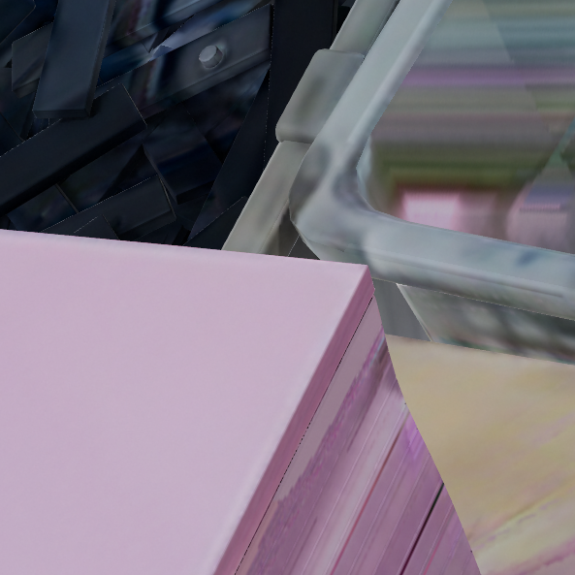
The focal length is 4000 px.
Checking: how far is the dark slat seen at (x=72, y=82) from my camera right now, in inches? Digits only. 49.5
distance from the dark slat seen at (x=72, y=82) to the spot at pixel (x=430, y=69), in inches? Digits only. 6.6
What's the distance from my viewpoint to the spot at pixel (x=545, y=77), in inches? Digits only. 46.6
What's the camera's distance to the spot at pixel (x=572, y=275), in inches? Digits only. 41.2
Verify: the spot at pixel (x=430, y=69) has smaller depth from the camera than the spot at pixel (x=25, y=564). nope
